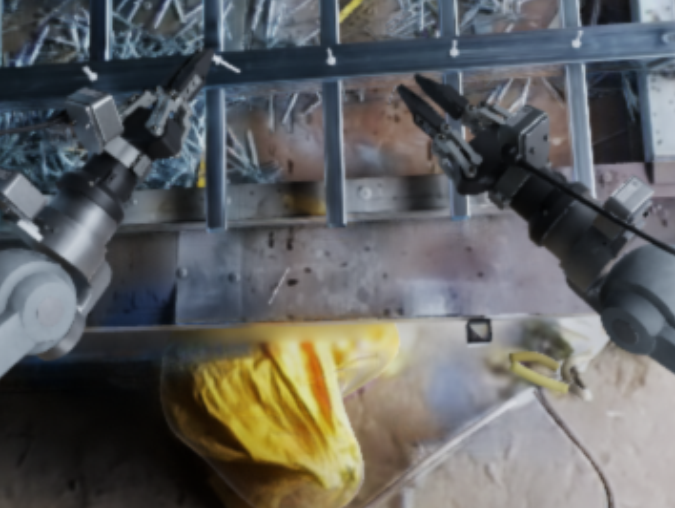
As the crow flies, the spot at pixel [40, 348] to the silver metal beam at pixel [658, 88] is 27 inches.
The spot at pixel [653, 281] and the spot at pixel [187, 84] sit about 18 inches from each other.
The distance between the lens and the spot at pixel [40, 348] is 34 inches.
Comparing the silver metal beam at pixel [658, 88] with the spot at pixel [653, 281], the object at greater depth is the silver metal beam at pixel [658, 88].
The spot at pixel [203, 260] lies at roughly 43 inches from the camera.
